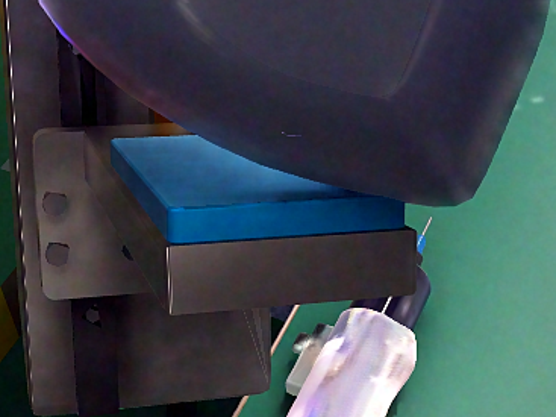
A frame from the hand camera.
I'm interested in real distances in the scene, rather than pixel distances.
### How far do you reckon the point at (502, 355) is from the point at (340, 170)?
33.9 cm

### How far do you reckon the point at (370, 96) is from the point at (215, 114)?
1.3 cm

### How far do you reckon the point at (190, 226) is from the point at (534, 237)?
38.0 cm

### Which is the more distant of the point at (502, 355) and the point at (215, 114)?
the point at (502, 355)

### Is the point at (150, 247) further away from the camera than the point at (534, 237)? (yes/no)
no

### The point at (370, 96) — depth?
8.2 cm

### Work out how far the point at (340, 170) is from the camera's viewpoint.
8.8 cm

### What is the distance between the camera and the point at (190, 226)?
9.0 cm

